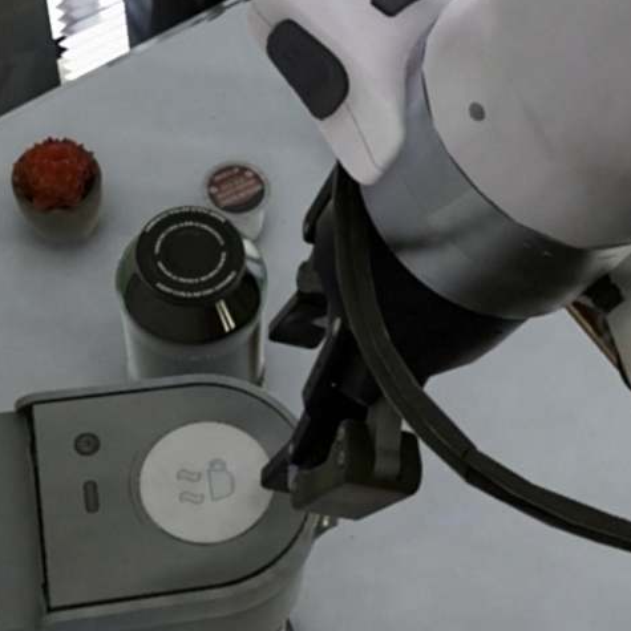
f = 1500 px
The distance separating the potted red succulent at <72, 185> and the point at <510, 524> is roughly 37.9 centimeters.
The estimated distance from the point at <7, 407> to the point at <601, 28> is 75.1 centimeters.
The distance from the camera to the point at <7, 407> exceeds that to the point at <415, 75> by 61.6 centimeters.
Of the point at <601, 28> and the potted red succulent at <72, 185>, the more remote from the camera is the potted red succulent at <72, 185>.
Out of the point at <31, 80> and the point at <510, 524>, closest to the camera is the point at <510, 524>.
